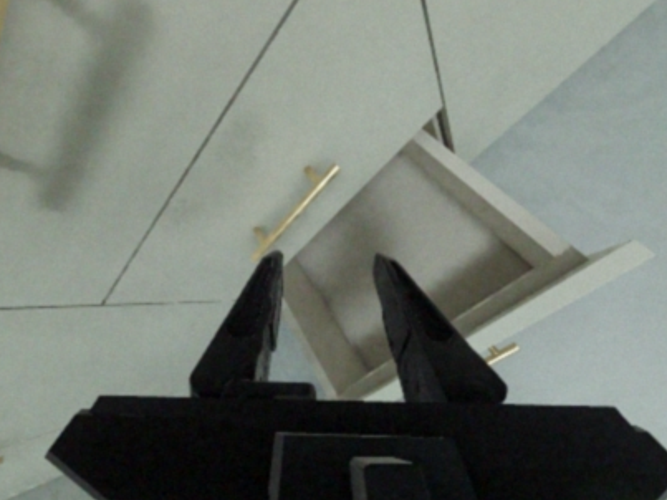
The lateral move that lines the hand up with the spot at (290, 274) is 2.0 in to the left.
The sideways correction needed to align the end effector with the spot at (126, 76) is 4.6 in to the left.
To reach the spot at (363, 287), the hand has to go right.
The approach-axis offset between the TCP and the spot at (290, 274) is 13.0 in.
The along-axis distance from the fingertips to the spot at (363, 287) works out to 11.6 in.
